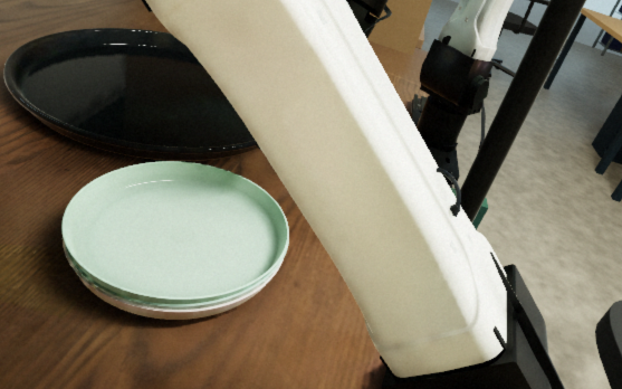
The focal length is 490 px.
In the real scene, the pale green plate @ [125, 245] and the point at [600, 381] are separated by 154.7 centimetres, point to point.
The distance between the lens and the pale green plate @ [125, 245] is 42.0 centimetres.
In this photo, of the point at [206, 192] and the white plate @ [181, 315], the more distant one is the point at [206, 192].
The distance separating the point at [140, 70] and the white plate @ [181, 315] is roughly 46.5 centimetres.
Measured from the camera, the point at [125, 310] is 37.8 centimetres away.
